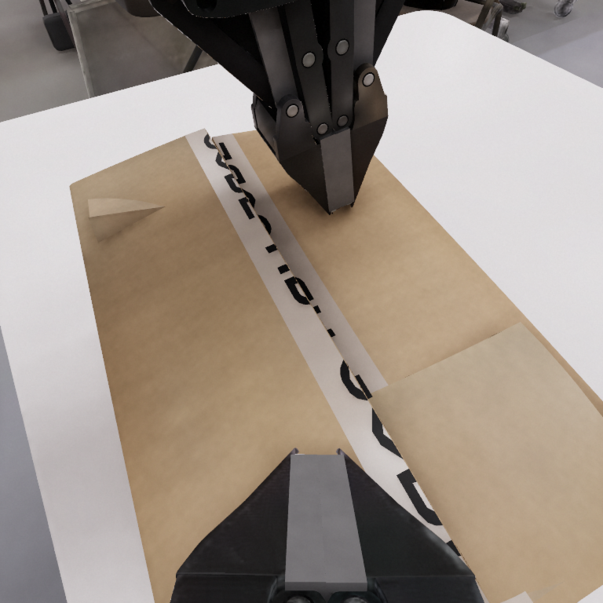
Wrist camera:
[request] I'm checking: the surface at (x=180, y=397) further than 2.9 in from the camera?
[reply] yes
[request] Work out how far the surface at (x=180, y=397) is from the surface at (x=497, y=276). Answer in inches.
[reply] 9.8 in
[request] Quick sanity check: the surface at (x=132, y=485) more than 6 in out from the camera?
[reply] no
